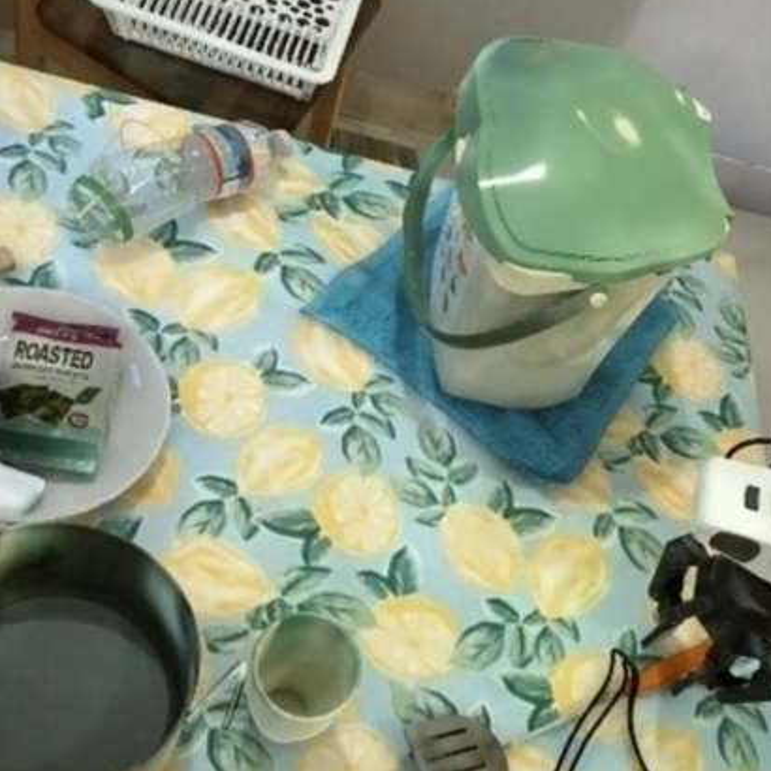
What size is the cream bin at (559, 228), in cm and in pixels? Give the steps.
Physical span: about 32.4 cm
Edge pixels: (473, 400), (642, 62)
Apparent span = sqrt((642 - 473)^2 + (400 - 62)^2) = 378 px
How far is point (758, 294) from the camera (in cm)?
237.8
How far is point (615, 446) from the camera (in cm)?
103.3
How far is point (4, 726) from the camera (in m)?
0.740
